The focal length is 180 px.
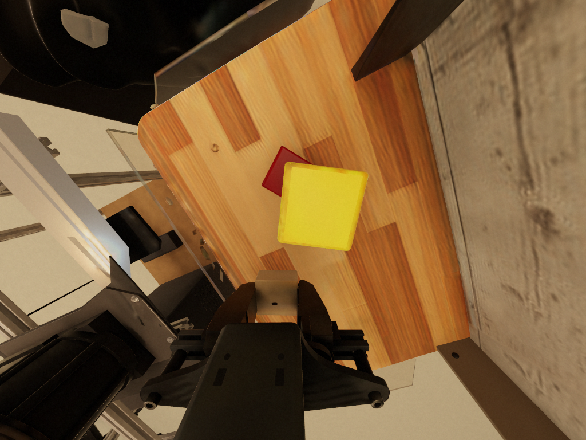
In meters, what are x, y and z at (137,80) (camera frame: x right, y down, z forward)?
(-0.241, -0.216, 0.276)

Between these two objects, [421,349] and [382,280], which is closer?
[382,280]

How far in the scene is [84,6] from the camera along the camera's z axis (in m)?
0.170

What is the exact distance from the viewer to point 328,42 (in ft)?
0.465

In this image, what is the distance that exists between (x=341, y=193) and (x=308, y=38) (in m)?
0.158

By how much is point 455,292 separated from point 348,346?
0.201 m

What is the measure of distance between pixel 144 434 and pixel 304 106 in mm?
593

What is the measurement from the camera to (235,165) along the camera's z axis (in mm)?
173

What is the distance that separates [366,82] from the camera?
0.488 ft

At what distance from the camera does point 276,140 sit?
165 millimetres

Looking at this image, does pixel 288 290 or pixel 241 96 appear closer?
pixel 288 290

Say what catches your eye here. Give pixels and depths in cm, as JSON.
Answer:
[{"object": "natural wood block", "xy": [284, 296], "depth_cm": 12.6}, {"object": "yellow cube", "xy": [319, 201], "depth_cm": 6.1}]

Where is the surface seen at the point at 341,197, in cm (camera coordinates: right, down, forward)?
(1.7, -0.8, 6.1)

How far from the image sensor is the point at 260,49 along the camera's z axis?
14.5cm

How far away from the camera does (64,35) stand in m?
0.180

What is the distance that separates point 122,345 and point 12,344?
176mm

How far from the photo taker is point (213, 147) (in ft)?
0.552
